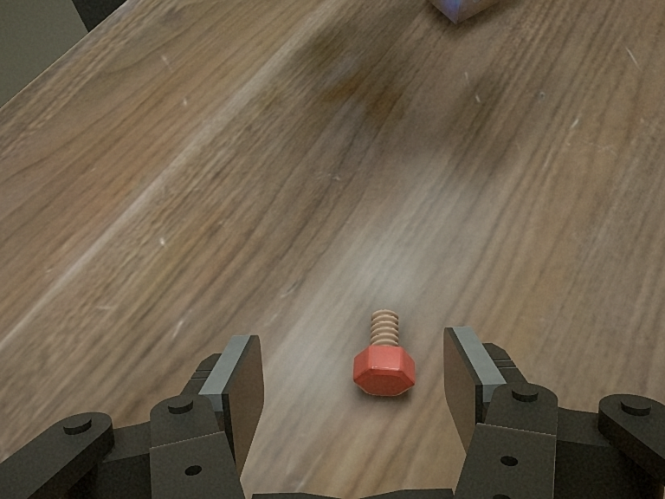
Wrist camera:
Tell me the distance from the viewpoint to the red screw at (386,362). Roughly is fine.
Around 22 cm.
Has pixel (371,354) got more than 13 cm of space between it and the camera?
Yes
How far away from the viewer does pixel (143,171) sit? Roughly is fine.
Around 29 cm.
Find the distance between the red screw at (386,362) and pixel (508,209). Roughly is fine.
Looks like 11 cm.
